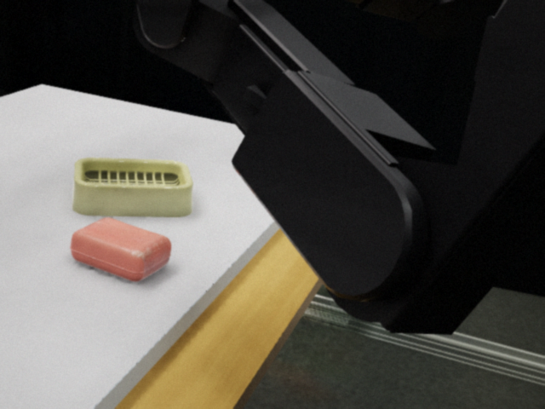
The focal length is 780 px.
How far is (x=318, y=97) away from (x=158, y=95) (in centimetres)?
180.8

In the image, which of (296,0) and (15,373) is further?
(296,0)

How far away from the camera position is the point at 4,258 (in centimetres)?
69.0

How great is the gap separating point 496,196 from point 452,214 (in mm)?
27

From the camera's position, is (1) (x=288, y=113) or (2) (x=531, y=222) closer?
(2) (x=531, y=222)

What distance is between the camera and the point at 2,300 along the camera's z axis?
2.049ft

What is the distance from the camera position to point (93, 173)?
2.850 feet

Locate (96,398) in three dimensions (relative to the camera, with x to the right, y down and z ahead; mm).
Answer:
(-118, 130, 522)

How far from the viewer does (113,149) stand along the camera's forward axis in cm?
99.4

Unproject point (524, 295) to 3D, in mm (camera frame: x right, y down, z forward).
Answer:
(716, 257, 2210)

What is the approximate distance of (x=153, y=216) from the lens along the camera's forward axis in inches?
31.93

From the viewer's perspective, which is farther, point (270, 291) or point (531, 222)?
point (270, 291)

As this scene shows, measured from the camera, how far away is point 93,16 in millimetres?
2294

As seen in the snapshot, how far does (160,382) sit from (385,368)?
1272mm

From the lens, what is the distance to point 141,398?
1.834ft

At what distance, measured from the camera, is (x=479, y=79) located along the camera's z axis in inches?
16.80

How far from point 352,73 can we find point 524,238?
1.686 meters
